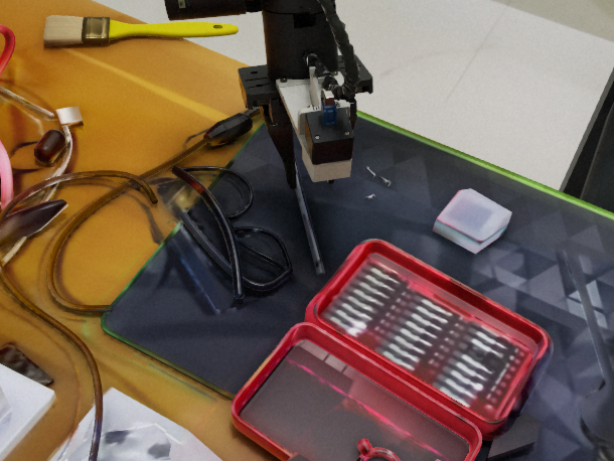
How far are the red bit set case at [426, 348] and the red strap at [1, 156] from each other?
1) 397 mm
2) 280 mm
Answer: 1
What's the spatial distance between the surface at [389, 178] and the thin grey rod at [312, 238]?
1) 22 mm
2) 103 mm
3) 48 mm
Answer: 2
Tell me how far into the scene the surface at [208, 263] sits, measured from the camera.
1) 663 mm
2) 354 mm
Answer: 1
